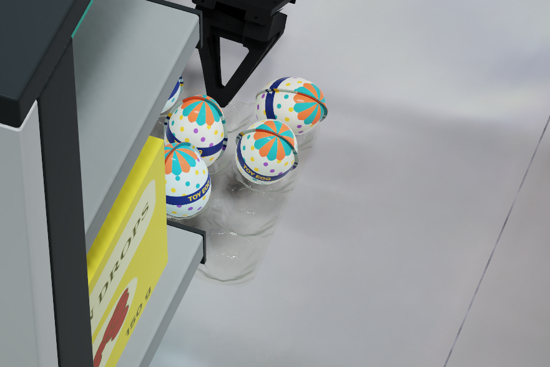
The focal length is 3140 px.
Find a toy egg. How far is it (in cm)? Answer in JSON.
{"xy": [299, 115], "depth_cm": 250.4}
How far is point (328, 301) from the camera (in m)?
2.54
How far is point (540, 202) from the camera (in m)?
2.60
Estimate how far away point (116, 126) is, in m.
1.64
